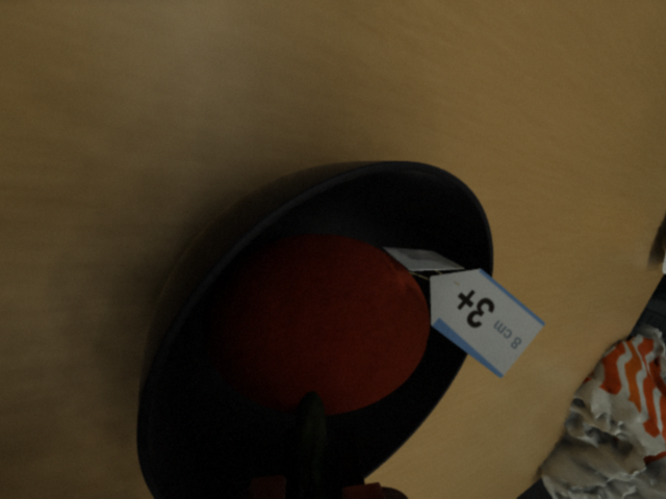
Estimate depth: the red plush vegetable at (335, 296). Measure in metres.
around 0.111 m
distance the spot at (385, 447) and the crumpled striped bag at (623, 458)
Measure in metres.
around 0.788 m
Tell me the distance between the camera and the crumpled striped bag at (623, 458). Measure in metres.
around 0.713 m
Depth to the spot at (131, 175), please. Measure in metres.
around 0.135 m
What's the depth to the spot at (497, 175) in metres?
around 0.281 m
Which one is farther, camera-wise: the spot at (288, 319) or the spot at (385, 447)?
the spot at (385, 447)
